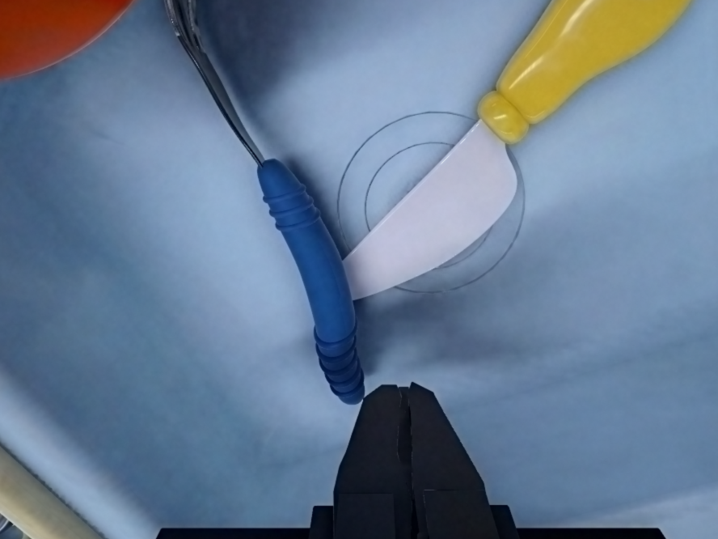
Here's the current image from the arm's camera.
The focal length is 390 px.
In this image, the depth of the knife seen at (x=589, y=26) is roughly 93 mm.
The estimated depth of pixel (x=593, y=297) from the camera is 136 mm.
From the camera's viewpoint, the farther of pixel (x=651, y=310) and the blue handled fork seen at (x=290, y=201) is pixel (x=651, y=310).
Pixel (x=416, y=300) sits 140 mm from the camera.
